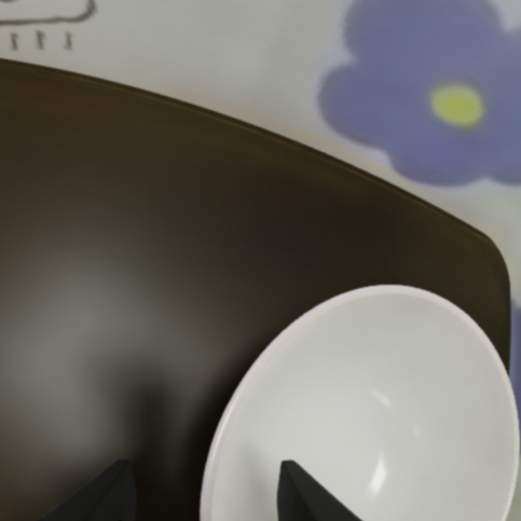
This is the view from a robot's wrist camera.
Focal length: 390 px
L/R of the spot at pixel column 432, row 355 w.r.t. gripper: Right.
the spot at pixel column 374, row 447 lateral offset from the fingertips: Right by 7 cm.
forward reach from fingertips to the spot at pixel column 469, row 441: 3 cm.
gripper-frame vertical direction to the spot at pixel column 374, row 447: Down.
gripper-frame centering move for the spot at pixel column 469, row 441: Right by 10 cm and down by 2 cm.
